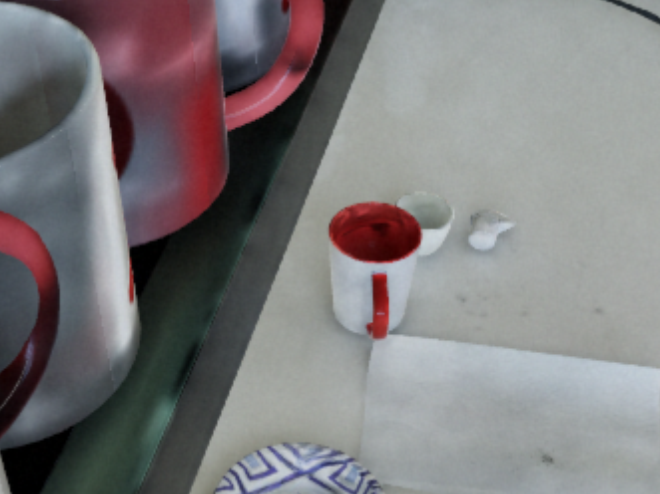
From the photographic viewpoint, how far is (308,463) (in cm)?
113.7

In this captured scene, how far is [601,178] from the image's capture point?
58.87 inches

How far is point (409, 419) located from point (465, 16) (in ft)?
2.351

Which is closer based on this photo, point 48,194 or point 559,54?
point 48,194

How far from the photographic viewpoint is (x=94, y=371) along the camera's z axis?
343 millimetres

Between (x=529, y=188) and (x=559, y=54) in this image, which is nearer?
(x=529, y=188)

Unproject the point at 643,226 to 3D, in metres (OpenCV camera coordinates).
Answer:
(0.338, -0.023, 1.436)

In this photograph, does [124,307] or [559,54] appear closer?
[124,307]

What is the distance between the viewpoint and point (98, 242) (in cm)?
32.5

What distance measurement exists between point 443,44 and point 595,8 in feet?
0.753

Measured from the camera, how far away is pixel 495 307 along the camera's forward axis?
1.331 metres

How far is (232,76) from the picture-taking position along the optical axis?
0.464 metres

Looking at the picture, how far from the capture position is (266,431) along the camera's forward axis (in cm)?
119.5

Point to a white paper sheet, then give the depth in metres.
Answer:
(587,453), 1.193 metres

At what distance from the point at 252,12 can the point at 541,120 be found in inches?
45.57

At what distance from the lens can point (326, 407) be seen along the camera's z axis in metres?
1.221

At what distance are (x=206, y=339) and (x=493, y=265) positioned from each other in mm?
1018

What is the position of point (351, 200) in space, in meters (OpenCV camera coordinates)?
(0.024, -0.052, 1.449)
